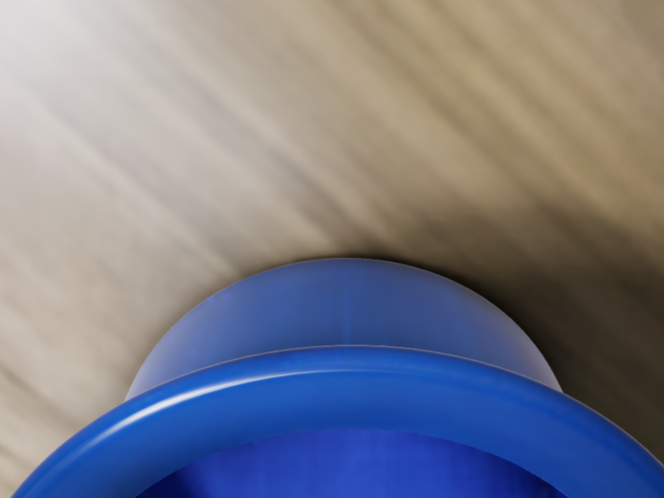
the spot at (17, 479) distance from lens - 151 mm.
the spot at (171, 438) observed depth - 95 mm.
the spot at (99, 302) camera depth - 140 mm.
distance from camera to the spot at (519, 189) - 134 mm.
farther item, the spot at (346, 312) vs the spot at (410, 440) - The spot at (410, 440).
